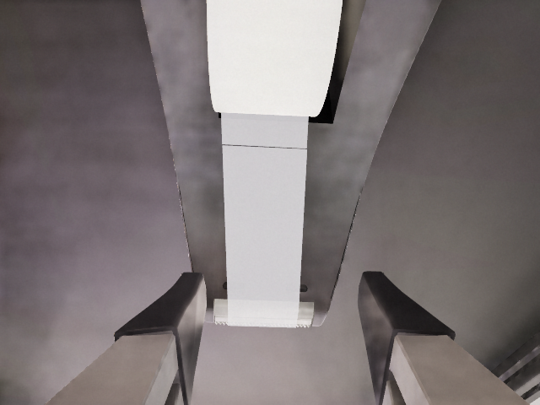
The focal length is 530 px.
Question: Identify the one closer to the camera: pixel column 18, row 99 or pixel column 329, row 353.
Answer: pixel column 18, row 99

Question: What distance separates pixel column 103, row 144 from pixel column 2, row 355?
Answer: about 20.2 cm

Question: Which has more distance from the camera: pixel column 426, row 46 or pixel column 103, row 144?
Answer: pixel column 103, row 144

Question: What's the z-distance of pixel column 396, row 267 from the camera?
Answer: about 24.1 cm

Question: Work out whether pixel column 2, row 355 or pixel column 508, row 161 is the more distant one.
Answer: pixel column 2, row 355

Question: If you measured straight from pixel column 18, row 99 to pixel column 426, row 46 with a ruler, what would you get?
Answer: about 12.7 cm

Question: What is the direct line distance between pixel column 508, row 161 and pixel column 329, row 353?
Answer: about 16.9 cm

